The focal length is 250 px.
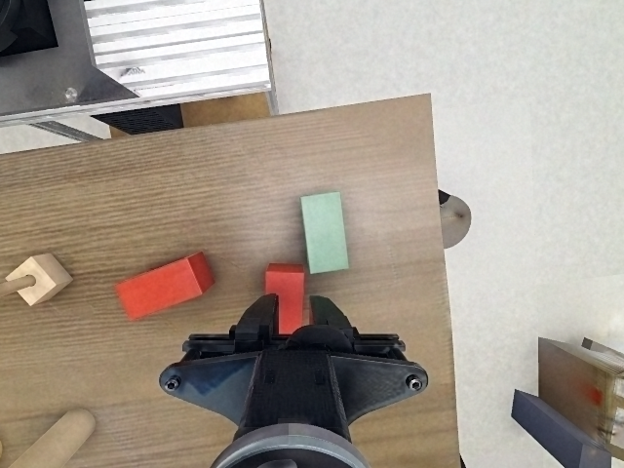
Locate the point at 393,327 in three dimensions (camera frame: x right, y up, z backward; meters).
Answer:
(0.073, -0.084, -0.232)

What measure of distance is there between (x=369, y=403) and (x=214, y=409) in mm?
59

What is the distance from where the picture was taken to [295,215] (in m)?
0.215

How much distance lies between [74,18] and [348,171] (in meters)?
0.252

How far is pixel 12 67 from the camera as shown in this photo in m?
0.186

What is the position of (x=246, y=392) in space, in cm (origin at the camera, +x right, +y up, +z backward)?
(-2.5, -6.0, -9.4)

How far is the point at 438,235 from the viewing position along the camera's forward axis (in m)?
0.226

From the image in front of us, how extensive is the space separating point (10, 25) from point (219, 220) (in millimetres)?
199

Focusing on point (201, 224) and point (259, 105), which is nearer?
point (201, 224)

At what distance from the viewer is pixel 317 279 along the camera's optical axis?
8.74 inches

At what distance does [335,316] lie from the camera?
0.122 metres

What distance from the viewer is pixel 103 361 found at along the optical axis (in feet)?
0.705

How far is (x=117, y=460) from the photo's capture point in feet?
0.739

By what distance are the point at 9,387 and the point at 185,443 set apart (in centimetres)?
16.9

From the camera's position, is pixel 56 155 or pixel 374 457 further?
pixel 374 457

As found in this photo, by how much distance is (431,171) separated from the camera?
22.0 centimetres
